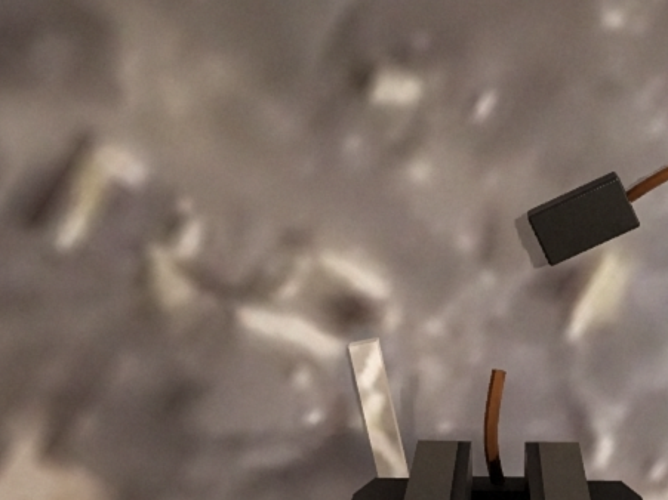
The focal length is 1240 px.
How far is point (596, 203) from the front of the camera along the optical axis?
169 mm

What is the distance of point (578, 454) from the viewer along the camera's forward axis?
0.147m

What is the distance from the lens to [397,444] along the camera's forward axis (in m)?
0.184

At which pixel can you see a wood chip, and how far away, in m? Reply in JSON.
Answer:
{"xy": [363, 360], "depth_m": 0.182}

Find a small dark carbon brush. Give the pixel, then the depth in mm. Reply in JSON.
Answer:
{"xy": [610, 206], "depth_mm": 169}

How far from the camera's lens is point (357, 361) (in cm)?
18.2

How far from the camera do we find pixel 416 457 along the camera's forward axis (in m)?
0.148

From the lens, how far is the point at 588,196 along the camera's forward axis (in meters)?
0.169

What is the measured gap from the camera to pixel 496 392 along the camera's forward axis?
15.3 cm

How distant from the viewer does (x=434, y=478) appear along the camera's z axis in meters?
0.142
